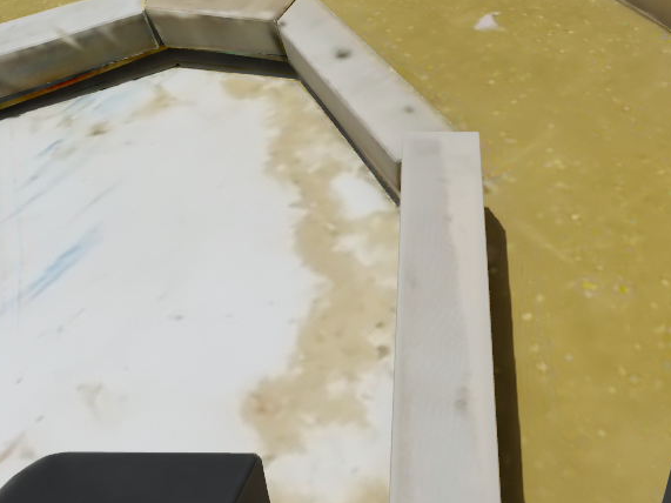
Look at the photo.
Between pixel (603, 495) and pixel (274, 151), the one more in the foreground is pixel (603, 495).
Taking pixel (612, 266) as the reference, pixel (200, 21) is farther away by 8.6cm.
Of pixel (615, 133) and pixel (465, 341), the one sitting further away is pixel (615, 133).
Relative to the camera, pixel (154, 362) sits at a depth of 22.2cm.
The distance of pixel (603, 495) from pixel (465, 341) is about 6.8cm.
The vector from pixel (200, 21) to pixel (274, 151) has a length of 8.0cm.
